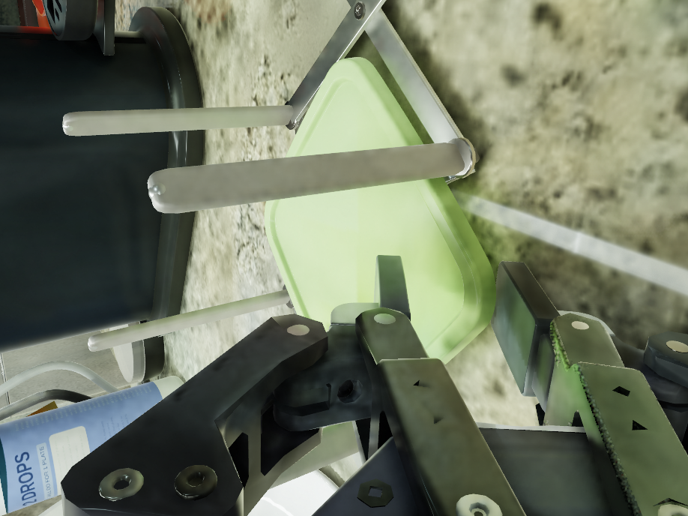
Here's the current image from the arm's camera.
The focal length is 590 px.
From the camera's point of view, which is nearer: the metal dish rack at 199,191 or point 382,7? The metal dish rack at 199,191.
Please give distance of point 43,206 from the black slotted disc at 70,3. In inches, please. 4.9 inches.
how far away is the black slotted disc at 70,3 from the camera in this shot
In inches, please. 11.4 inches.
